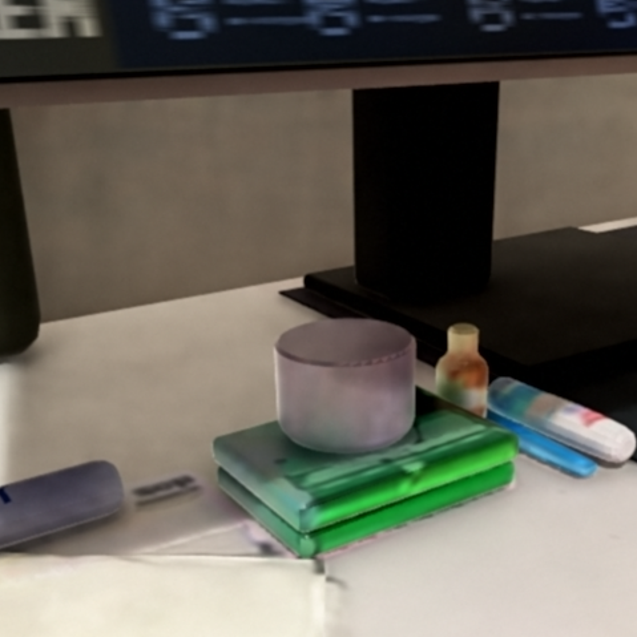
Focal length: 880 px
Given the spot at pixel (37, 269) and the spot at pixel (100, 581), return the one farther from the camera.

spot at pixel (37, 269)

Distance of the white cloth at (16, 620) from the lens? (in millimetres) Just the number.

216

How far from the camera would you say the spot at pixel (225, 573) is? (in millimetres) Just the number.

235

